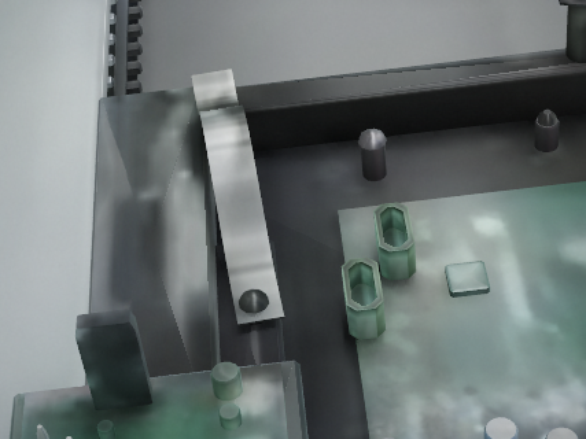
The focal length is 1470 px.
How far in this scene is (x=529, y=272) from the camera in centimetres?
31.1

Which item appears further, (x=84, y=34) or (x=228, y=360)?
(x=84, y=34)

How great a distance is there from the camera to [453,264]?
312mm

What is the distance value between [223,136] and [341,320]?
1.85 inches

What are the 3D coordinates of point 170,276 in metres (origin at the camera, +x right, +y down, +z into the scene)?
(-0.025, 0.012, 0.301)

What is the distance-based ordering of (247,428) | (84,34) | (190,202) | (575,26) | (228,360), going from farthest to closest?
(84,34) > (575,26) > (190,202) > (228,360) > (247,428)

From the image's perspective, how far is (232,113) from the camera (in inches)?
12.63

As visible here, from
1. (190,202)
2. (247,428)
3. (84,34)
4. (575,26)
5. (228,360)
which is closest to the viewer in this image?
(247,428)

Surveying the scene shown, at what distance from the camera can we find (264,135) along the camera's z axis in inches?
13.67

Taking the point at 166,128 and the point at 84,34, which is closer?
the point at 166,128

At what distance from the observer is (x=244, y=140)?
12.41 inches

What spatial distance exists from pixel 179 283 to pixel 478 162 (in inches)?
3.24

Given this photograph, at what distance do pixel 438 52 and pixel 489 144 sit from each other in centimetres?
20.6

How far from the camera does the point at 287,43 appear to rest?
560mm

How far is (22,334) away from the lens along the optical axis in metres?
0.294

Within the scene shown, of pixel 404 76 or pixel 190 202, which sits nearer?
pixel 190 202

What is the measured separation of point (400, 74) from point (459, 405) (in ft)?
0.308

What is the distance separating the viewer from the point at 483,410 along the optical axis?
11.18 inches

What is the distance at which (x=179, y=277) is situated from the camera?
0.301 meters

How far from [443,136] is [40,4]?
0.370 feet

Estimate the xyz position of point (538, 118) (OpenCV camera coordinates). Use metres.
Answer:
(0.056, -0.023, 0.338)

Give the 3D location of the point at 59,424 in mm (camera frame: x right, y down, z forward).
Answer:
(-40, 35, 249)

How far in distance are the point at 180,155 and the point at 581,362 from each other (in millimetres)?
101
